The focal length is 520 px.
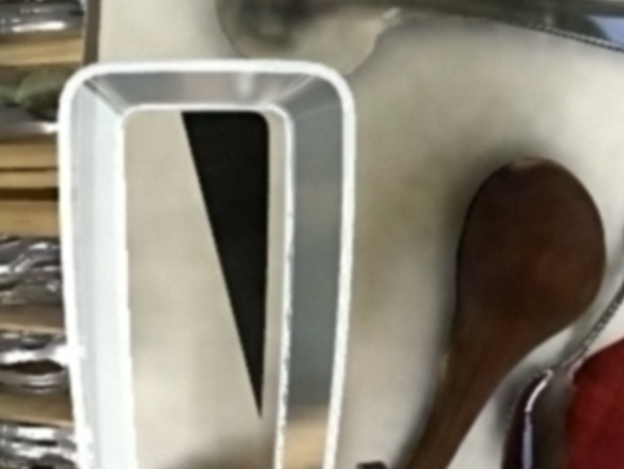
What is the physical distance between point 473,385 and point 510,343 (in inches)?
0.77

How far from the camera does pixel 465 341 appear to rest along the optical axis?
164 mm

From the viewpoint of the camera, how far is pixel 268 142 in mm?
152

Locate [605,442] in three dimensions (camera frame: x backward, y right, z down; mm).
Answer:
(-184, 127, 85)

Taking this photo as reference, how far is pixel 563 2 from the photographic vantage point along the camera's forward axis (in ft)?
0.511

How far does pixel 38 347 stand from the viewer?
12.71 inches

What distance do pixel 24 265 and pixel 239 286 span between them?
0.754 ft

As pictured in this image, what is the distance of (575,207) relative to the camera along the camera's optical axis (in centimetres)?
16.7

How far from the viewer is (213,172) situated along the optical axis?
0.491ft

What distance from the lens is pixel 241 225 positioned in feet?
0.505

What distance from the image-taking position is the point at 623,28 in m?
0.166

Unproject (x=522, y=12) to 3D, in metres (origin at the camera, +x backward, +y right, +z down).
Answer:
(-0.151, 0.072, -0.070)

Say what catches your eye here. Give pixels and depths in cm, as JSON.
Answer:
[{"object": "tray", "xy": [308, 334], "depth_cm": 13.4}, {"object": "wooden spoon", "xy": [548, 219], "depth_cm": 17.0}]
